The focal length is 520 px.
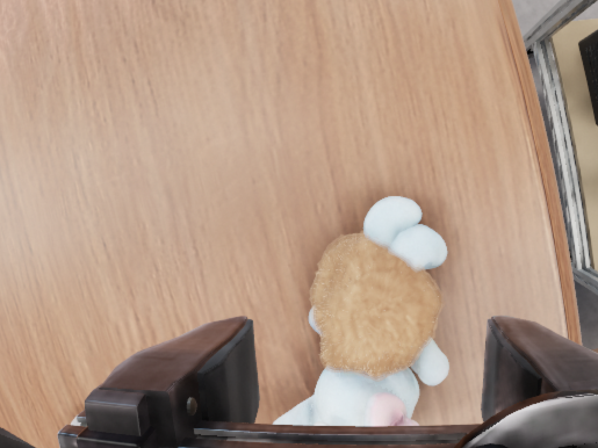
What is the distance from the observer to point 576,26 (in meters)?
0.585

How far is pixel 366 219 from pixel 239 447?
0.354ft

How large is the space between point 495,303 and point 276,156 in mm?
97

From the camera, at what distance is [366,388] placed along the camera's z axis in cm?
15.8

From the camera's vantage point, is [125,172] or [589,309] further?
[589,309]

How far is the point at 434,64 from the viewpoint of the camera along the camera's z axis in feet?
0.575

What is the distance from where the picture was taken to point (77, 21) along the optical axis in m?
0.197

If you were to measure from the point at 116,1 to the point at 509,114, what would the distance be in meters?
0.162

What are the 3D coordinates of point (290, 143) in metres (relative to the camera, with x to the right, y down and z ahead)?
(-0.003, -0.029, 0.186)

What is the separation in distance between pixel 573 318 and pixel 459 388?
53mm

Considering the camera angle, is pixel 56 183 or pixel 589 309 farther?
pixel 589 309

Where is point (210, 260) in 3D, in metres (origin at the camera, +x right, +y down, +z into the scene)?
(-0.034, 0.014, 0.196)

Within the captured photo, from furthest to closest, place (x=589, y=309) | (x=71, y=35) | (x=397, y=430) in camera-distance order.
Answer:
(x=589, y=309), (x=71, y=35), (x=397, y=430)

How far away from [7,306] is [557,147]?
0.645 m

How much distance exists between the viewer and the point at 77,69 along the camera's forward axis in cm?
19.9

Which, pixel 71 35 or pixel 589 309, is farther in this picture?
pixel 589 309

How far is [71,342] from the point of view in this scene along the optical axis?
21.1 centimetres

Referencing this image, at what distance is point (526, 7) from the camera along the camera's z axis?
2.414 ft

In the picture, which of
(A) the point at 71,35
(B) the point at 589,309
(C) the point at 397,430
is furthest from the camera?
(B) the point at 589,309

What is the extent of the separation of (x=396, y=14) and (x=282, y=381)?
146mm

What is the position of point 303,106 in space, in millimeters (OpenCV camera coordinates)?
(1, -43, 184)

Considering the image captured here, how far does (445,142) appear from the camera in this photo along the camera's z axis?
177 mm

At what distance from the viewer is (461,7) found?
0.171 m
